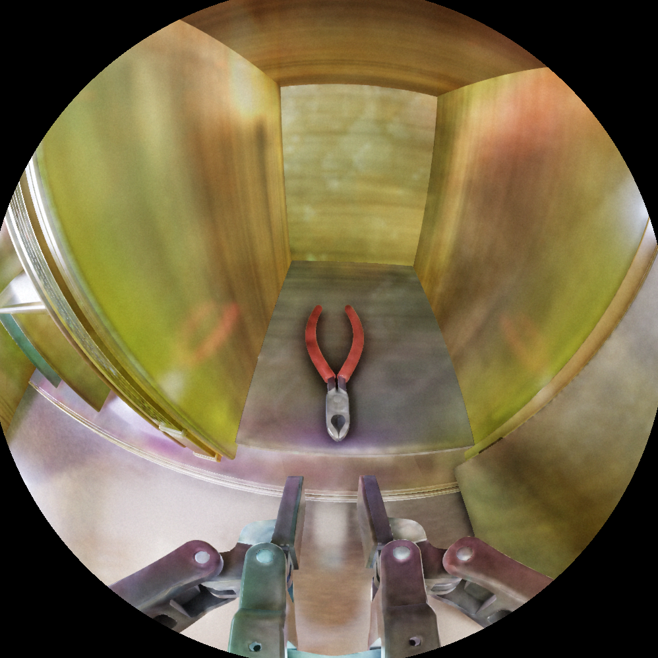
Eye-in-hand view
**Question:** Could you estimate how far the wire cutters near (340, 399) is from the camera?
A. 5.8 in
B. 9.6 in
C. 15.8 in
**Answer:** A

**Question:** distance camera point (434, 538)
A. 3.6 in
B. 7.5 in
**Answer:** A

**Question:** What is the direct line distance between the wire cutters near (340, 399) and point (316, 572)?
A. 4.5 in
B. 3.1 in
**Answer:** A

**Question:** distance from point (295, 483) to point (355, 252)?
A. 10.5 in
B. 5.1 in
**Answer:** A

**Question:** Give the depth of point (97, 444) relative to the camera.
A. 8.7 in
B. 2.4 in
C. 16.6 in
D. 4.6 in
**Answer:** D

**Question:** Compared with point (316, 572), is point (355, 252) farther from the camera?
A. Yes
B. No
**Answer:** A

**Question:** Is point (546, 366) nearer than 1.4 in to the camera or not?
A. Yes
B. No
**Answer:** B

